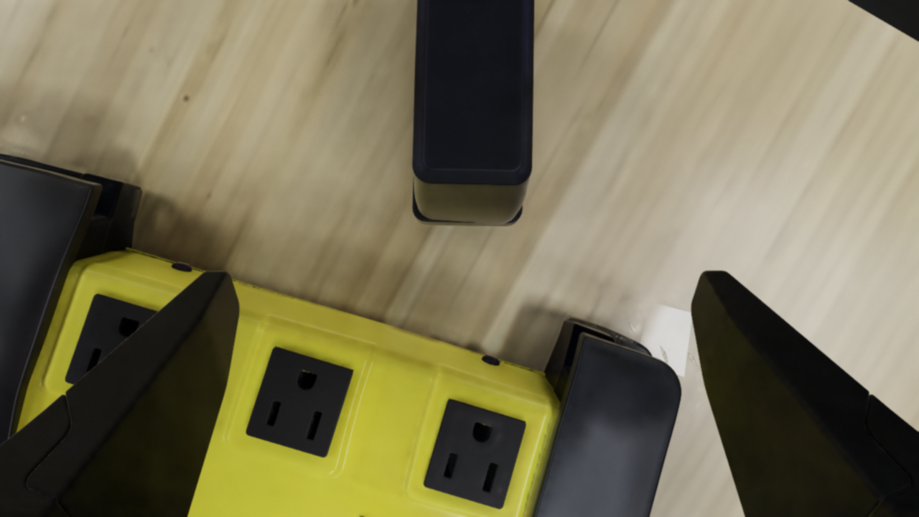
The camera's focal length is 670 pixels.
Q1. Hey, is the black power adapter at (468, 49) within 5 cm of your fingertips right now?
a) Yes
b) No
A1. b

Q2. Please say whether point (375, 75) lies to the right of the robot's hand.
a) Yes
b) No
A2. b

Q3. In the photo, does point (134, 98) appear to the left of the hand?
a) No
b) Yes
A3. b

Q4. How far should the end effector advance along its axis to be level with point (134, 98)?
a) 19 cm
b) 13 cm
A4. b

